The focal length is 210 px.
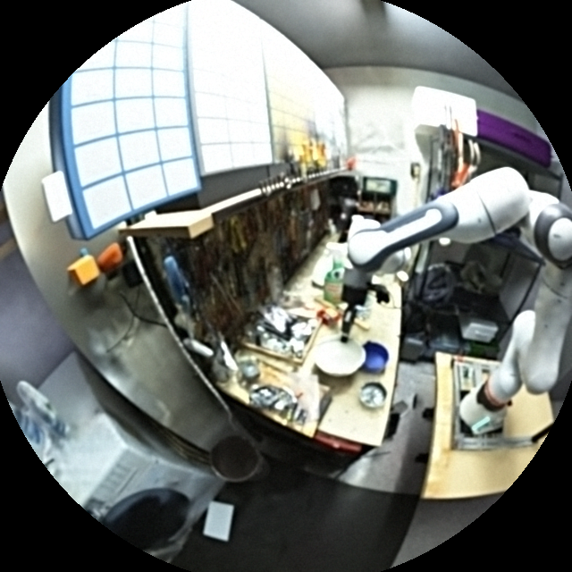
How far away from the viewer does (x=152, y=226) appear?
27.2cm

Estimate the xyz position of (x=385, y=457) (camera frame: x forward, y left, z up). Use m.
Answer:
(0.928, -0.659, -1.132)

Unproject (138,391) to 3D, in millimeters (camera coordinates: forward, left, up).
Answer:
(444, 429, -307)

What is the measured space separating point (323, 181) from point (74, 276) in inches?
54.97

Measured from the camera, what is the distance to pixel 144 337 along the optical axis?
463 millimetres

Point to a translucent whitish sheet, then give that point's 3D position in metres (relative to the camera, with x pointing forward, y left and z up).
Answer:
(307, 390), at (0.539, -0.062, -0.297)

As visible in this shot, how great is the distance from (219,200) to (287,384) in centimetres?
51.6

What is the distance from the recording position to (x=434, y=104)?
0.581m

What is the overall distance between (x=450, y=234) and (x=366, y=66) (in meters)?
1.709

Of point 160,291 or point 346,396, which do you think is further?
point 346,396

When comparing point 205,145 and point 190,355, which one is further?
point 190,355

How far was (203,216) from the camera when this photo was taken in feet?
0.843

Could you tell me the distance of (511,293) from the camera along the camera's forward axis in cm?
107.1

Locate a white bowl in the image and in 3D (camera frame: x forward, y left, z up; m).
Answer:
[328, 356], at (0.582, -0.126, -0.208)

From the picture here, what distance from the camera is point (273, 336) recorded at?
0.696 metres

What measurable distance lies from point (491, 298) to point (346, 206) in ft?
4.359

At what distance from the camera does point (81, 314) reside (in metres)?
0.294

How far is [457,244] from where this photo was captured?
4.337 feet

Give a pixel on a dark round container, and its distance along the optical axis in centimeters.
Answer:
[235,461], 88.5 centimeters

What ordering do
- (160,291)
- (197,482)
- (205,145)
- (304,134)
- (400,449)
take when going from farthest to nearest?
(400,449) > (197,482) > (304,134) > (160,291) > (205,145)
